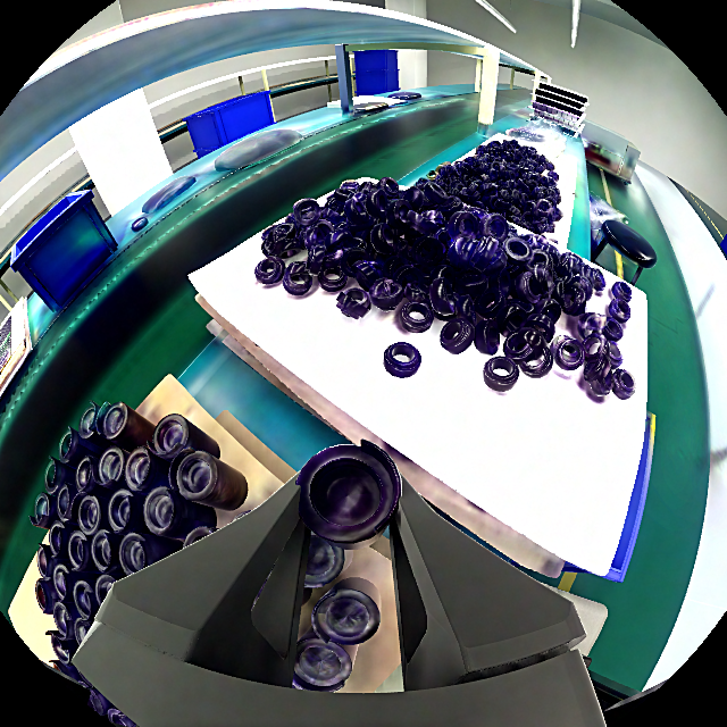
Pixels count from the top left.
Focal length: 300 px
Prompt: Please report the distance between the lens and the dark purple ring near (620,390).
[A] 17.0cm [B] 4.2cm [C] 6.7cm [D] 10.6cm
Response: A

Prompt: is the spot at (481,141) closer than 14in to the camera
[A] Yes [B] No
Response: B

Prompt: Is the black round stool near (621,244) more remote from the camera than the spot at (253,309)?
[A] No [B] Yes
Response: B

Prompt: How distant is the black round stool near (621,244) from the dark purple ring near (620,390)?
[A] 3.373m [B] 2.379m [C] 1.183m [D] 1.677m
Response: C

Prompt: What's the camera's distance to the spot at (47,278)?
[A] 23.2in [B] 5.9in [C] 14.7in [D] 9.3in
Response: C

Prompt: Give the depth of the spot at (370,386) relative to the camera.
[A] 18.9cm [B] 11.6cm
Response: A

